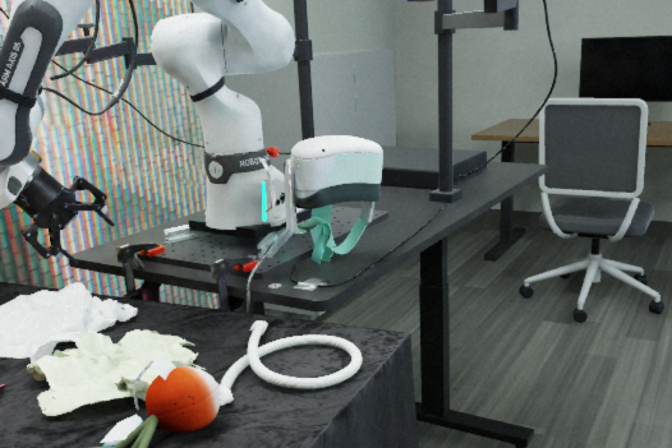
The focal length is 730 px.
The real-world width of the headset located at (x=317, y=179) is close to 16.8 cm.
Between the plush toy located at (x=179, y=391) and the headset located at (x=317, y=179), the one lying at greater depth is the headset.
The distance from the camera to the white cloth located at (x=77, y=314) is 108.3 cm.
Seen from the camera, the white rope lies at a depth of 89.5 cm.
